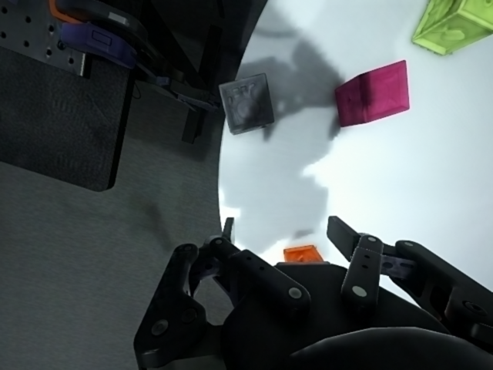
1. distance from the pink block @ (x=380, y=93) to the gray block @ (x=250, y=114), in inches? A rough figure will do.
About 6 in apart.
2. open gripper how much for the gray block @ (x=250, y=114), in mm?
About 54 mm, judging by the image.
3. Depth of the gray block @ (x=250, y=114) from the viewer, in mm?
201 mm from the camera.
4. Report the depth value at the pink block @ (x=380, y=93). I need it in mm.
The camera is 198 mm from the pink block @ (x=380, y=93).
